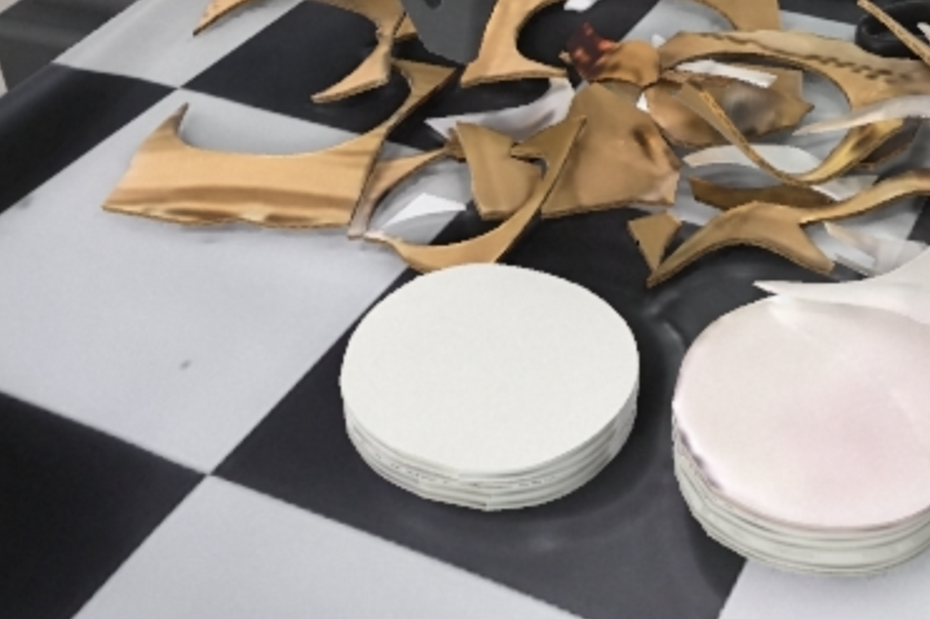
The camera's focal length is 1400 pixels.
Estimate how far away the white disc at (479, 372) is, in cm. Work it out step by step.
True span ≈ 7.3 cm
Edges: (341, 372), (638, 372)
Span in the image = 638 − 341 = 297 px
Distance = focal length × true span ÷ span in the image = 1400 × 7.3 ÷ 297 = 34.4 cm
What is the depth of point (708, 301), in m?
0.388
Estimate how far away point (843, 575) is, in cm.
30.8
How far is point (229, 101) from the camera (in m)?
0.480
